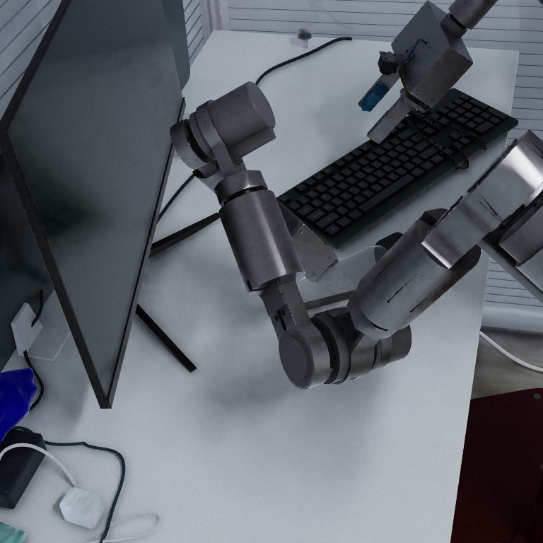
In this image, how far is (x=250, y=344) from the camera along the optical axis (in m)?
1.215

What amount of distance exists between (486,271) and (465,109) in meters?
0.394

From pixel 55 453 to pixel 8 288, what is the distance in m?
0.225

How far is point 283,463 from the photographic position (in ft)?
3.506

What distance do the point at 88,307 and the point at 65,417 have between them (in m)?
0.233

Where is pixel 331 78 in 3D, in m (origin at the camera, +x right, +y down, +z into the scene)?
(0.110, -0.354, 1.717)

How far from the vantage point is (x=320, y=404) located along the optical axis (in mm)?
1132

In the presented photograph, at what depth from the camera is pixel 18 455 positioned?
3.470 feet

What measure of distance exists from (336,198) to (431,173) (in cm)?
16.5

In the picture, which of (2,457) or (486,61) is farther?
(486,61)

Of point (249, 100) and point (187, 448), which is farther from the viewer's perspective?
point (187, 448)

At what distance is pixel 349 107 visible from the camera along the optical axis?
5.372 feet

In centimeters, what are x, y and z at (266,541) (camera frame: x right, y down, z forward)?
(-0.6, 28.7, 99.3)

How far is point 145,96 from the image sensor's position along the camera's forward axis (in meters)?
1.240

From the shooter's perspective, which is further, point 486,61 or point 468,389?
point 486,61

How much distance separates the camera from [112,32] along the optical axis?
1105mm

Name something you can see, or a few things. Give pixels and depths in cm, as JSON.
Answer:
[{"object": "black computer monitor", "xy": [117, 101], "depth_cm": 110.9}, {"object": "long black cable", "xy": [313, 51], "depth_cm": 179.0}, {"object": "white charger", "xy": [89, 508], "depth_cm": 100.4}]

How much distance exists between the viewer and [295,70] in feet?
5.741
